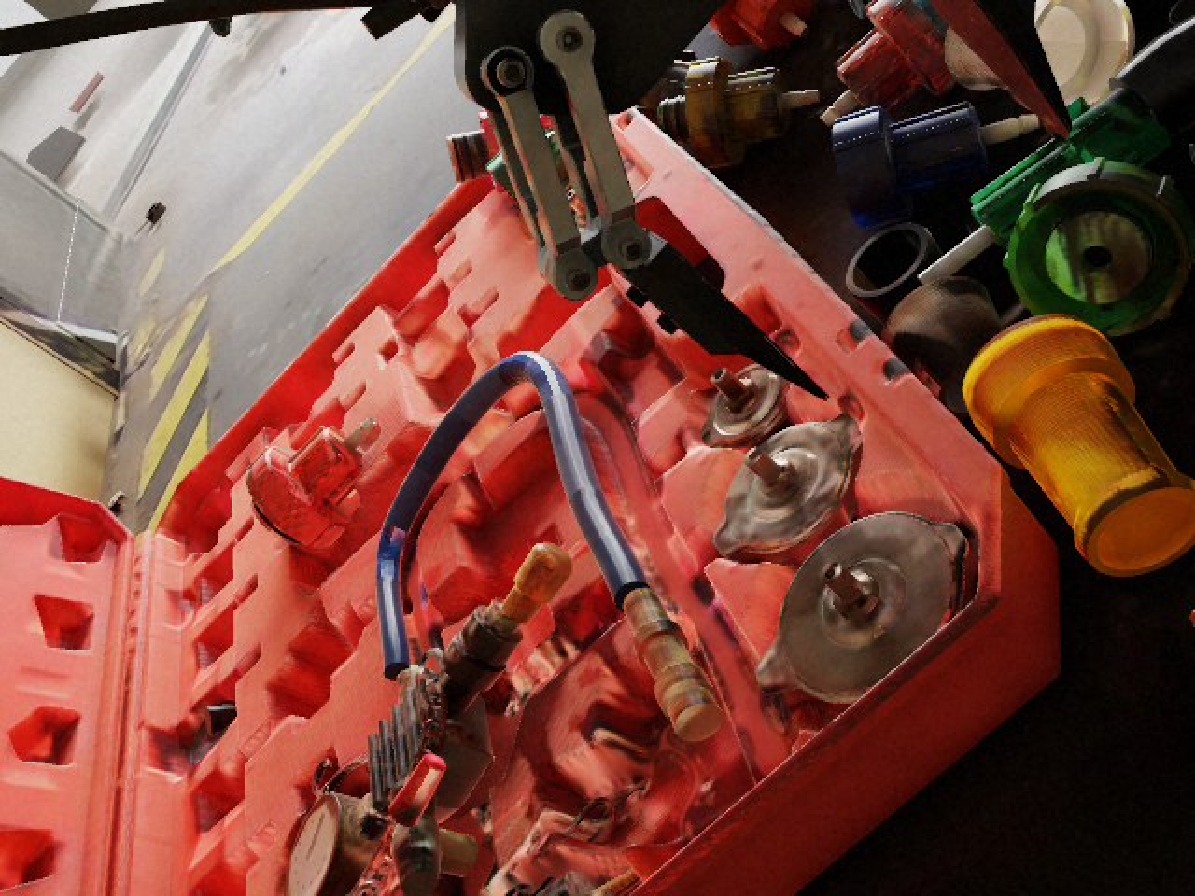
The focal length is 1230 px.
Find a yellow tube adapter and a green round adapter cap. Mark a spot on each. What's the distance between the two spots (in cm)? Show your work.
Yellow tube adapter: at (1044, 402), depth ≈ 39.2 cm
Green round adapter cap: at (1121, 213), depth ≈ 41.4 cm
Offset in the image plane ≈ 7.3 cm
Depth offset = 41.4 − 39.2 = 2.2 cm
Straight-line distance = √(offset in the image plane² + depth offset²) = √(7.3² + 2.2²) = 7.6 cm
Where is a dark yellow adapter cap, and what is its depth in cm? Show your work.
Position in the image: (760, 105)
Edges: (696, 154), (765, 69)
Size in the image = √((765 − 696)² + (154 − 69)²) = 109 px
True size ≈ 5.8 cm
Distance from the camera = focal length × true size ÷ size in the image = 1230 × 5.8 ÷ 109 = 65.4 cm
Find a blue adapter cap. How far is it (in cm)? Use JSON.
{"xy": [936, 152], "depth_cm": 53.0}
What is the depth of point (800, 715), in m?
0.405
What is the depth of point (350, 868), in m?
0.501
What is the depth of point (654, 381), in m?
0.584
